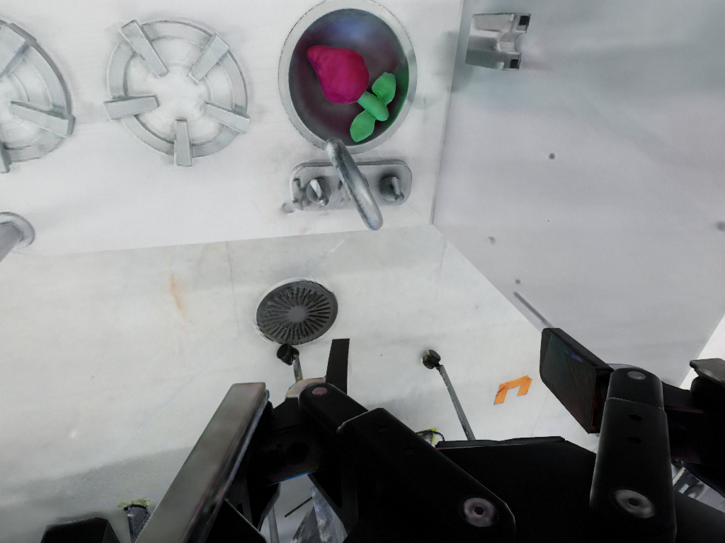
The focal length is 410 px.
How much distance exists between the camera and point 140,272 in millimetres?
973

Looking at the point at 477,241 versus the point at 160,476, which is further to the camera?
the point at 160,476

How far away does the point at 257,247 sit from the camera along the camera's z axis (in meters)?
1.025

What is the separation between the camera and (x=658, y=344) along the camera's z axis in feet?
0.900

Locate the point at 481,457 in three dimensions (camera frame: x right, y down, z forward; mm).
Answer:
(26, 41, 89)

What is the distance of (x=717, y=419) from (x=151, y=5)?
1.630ft

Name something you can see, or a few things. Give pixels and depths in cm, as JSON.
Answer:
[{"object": "toy tap knob", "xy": [317, 194], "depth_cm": 46.8}]

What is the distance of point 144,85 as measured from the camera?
1.357ft

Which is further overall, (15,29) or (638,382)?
(15,29)

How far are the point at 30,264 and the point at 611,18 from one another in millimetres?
1102

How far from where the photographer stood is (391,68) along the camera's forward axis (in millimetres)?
496

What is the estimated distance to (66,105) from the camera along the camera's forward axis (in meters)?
0.398

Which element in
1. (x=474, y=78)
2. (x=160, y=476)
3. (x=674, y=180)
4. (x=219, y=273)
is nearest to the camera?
(x=674, y=180)

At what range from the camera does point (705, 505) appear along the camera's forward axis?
2.90 inches

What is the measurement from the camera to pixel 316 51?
0.458 meters

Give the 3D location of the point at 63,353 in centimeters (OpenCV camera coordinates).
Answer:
(-75.2, 20.7, 102.4)

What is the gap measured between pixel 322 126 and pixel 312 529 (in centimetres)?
84.7

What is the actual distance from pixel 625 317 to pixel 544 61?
22.2cm
